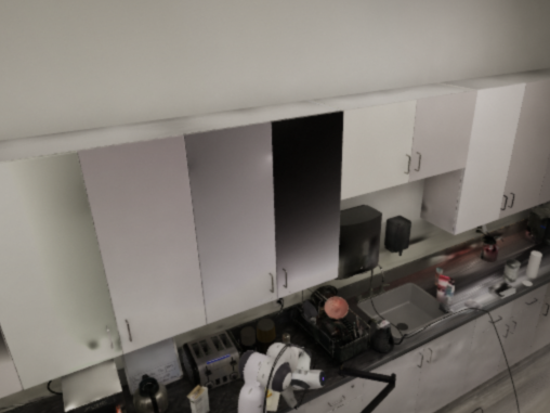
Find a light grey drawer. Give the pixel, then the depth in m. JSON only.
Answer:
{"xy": [319, 408], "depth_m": 2.472}

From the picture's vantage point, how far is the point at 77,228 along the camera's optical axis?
5.839ft

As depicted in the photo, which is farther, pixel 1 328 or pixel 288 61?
pixel 288 61

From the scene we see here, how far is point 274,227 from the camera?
2232 mm

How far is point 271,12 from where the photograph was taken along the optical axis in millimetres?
2183

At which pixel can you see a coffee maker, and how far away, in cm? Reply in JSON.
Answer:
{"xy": [84, 411], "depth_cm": 184.6}

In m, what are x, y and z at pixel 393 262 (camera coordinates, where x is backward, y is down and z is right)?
(-3.280, 0.413, 0.871)

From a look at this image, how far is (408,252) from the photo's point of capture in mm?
3321

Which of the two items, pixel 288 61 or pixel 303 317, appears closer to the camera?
pixel 288 61

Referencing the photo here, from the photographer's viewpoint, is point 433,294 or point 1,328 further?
point 433,294

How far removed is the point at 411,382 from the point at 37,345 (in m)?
2.160

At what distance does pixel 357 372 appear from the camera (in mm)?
2122

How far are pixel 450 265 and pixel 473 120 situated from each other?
4.228 feet

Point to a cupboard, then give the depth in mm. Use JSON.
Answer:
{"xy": [315, 177], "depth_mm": 2246}

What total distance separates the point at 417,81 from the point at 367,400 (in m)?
1.962

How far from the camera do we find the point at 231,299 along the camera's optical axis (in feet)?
7.419

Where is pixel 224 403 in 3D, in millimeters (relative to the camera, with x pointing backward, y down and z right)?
(-2356, 1027, -261)

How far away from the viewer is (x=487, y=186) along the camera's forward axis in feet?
9.760

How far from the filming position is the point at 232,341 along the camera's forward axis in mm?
2511

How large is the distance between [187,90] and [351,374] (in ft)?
5.039
